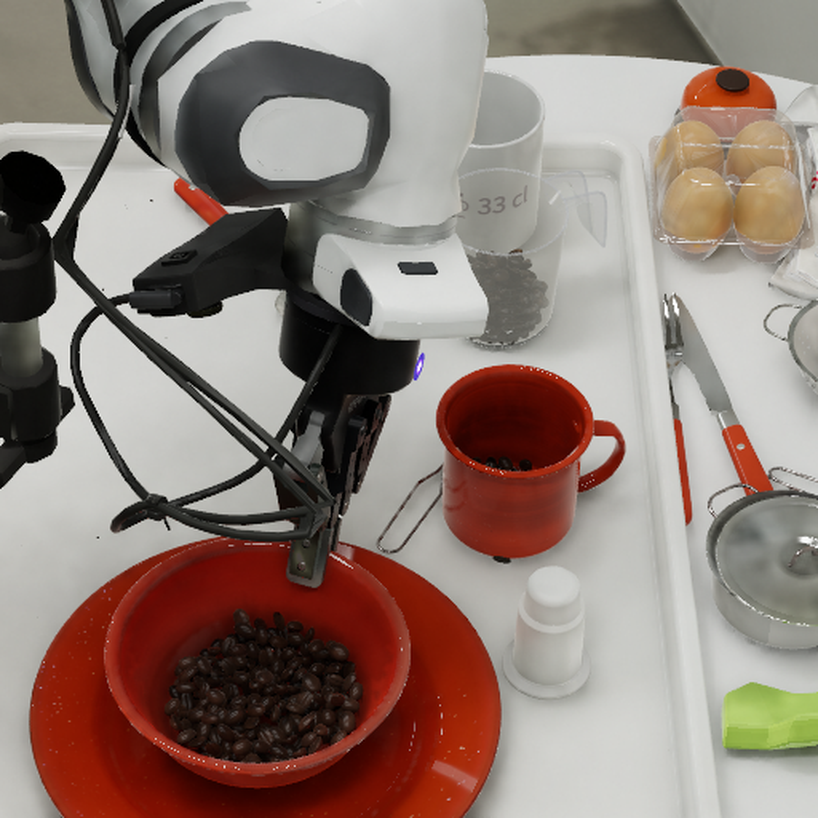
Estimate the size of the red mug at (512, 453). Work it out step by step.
Real span ≈ 11.2 cm
Edges: (451, 531), (569, 382)
Span in the image = sqrt((569 - 451)^2 + (531 - 382)^2) = 190 px
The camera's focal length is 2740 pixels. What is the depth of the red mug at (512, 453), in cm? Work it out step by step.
Distance = focal length * real span / span in the image = 2740 * 11.2 / 190 = 161.5 cm
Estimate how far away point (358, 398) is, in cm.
147.5
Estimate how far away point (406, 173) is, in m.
1.39
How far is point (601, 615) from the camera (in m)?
1.58
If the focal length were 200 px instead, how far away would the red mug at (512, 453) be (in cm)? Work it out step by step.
Distance = focal length * real span / span in the image = 200 * 11.2 / 190 = 11.8 cm
